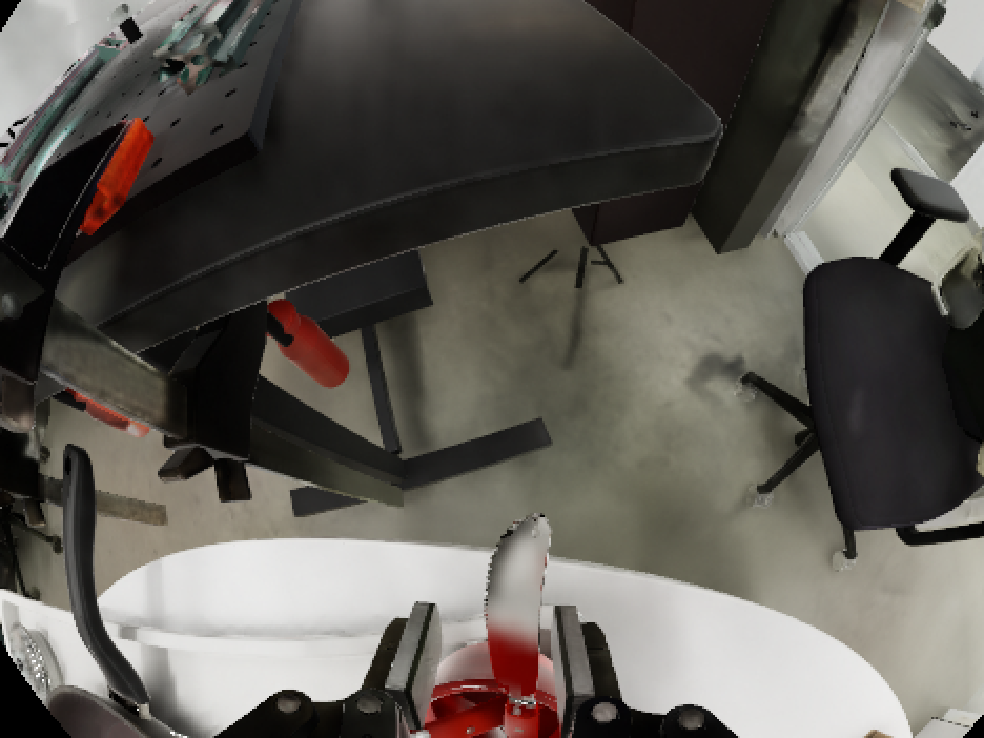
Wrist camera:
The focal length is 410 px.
To get the tool pointing straight at the spot at pixel (551, 22), which way do I go and by how much in inches?
0.8 to the right, 8.3 up
Checking: how far is the spot at pixel (551, 22) from my camera right now in inches? Leave out the unit.
5.1
The spot at pixel (165, 93): lateral and vertical shift needed to align the TCP in inches?
6.0 to the left, 7.8 up
